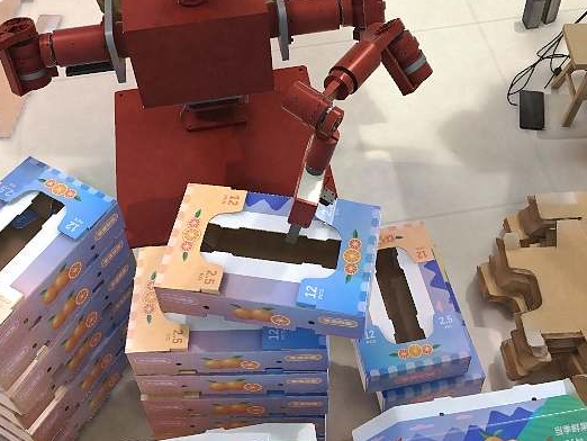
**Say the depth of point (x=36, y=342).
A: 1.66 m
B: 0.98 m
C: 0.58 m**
A

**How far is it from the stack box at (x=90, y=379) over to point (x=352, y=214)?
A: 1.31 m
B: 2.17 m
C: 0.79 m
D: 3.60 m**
C

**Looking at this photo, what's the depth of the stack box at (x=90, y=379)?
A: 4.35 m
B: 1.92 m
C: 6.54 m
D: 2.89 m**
B

